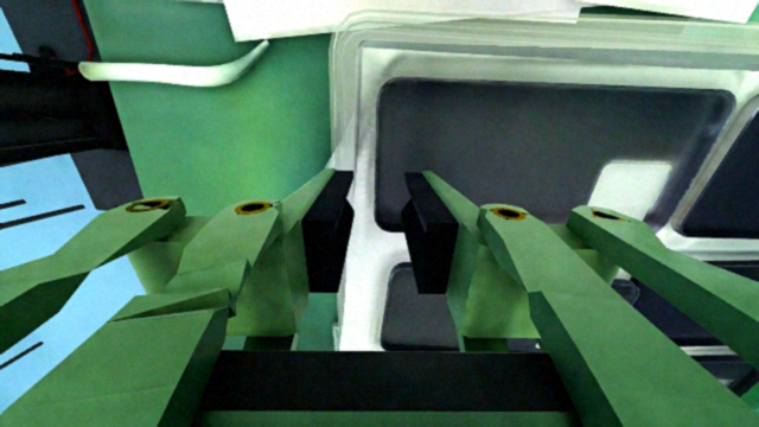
* **the point at x=600, y=1 camera distance:** 13.1 centimetres
* **camera depth of the point at x=357, y=131:** 12.6 centimetres
* **delta to the point at x=434, y=91 (gripper frame):** Right 2.8 centimetres; up 4.3 centimetres; forward 3.0 centimetres
